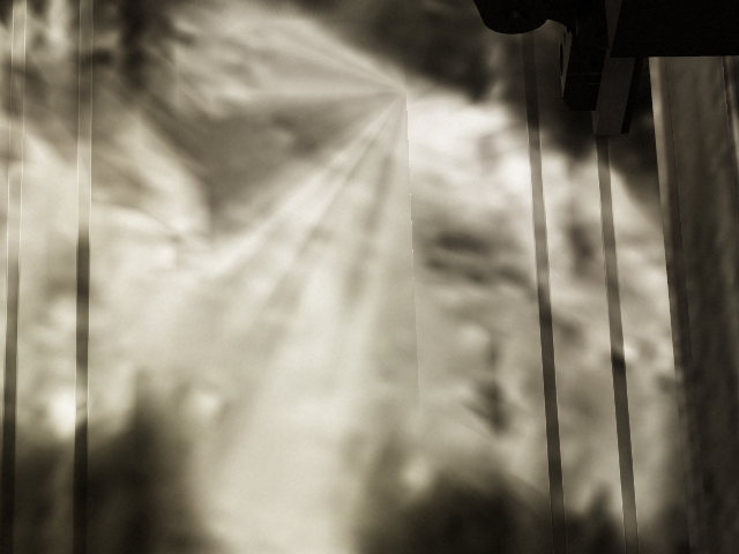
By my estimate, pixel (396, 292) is 57.6cm from the camera.
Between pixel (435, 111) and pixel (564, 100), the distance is 3.6cm.
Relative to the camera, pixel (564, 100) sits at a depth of 56.9cm.
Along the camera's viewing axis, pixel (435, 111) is 59.5cm out.
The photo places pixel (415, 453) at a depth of 56.1cm.
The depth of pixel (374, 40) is 60.2cm.
